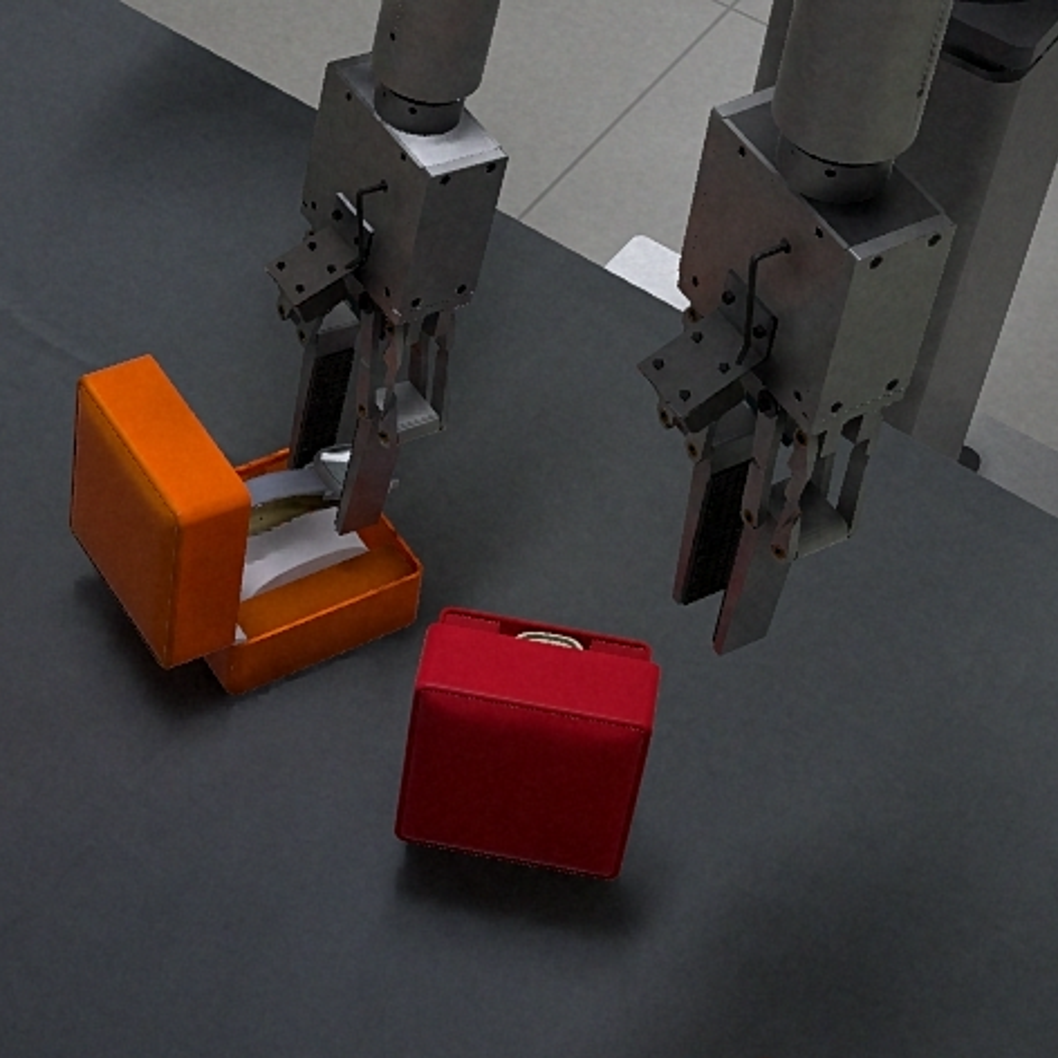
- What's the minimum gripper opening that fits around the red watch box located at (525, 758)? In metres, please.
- ~0.10 m
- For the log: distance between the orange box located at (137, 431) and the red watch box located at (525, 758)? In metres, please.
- ~0.23 m
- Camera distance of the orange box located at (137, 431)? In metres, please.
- ~1.29 m
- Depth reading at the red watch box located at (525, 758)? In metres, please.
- ~1.22 m
